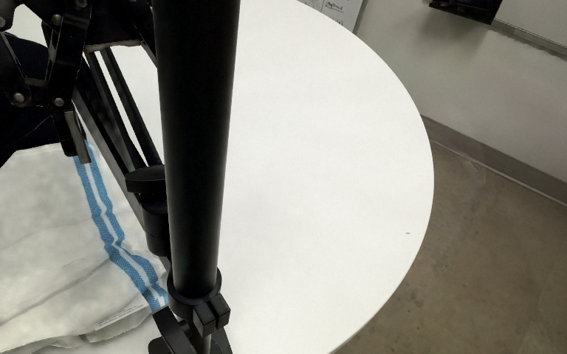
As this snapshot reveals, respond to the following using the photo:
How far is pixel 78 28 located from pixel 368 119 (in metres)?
0.548

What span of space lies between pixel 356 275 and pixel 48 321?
33.0 cm

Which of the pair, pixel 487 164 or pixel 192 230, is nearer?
pixel 192 230

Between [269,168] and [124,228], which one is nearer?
[124,228]

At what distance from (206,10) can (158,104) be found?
0.562m

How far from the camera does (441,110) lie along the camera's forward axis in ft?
5.614

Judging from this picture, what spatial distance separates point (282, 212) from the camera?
0.563 m

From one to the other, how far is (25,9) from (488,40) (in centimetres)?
136.7

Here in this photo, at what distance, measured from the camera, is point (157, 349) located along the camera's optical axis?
0.423m

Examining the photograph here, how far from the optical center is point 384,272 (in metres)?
0.529

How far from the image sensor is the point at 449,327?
126.7cm

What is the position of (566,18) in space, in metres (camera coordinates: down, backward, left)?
(-0.484, -1.303, -0.862)

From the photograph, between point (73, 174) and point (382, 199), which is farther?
point (382, 199)

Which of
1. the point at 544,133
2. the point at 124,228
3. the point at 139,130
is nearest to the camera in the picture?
the point at 139,130

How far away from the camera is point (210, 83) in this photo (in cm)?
14.4

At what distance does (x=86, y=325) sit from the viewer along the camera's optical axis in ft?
1.287

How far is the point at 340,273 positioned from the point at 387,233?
9.5cm

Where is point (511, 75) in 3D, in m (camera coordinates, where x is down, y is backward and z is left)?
(-0.355, -1.496, -0.796)

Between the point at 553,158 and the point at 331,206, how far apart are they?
139.1 centimetres

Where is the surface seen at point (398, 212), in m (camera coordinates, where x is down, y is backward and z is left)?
(0.050, -0.594, -0.159)

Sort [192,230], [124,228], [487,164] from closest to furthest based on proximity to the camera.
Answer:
1. [192,230]
2. [124,228]
3. [487,164]

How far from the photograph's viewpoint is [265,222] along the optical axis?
548 mm

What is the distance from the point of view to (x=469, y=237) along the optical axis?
4.932 ft
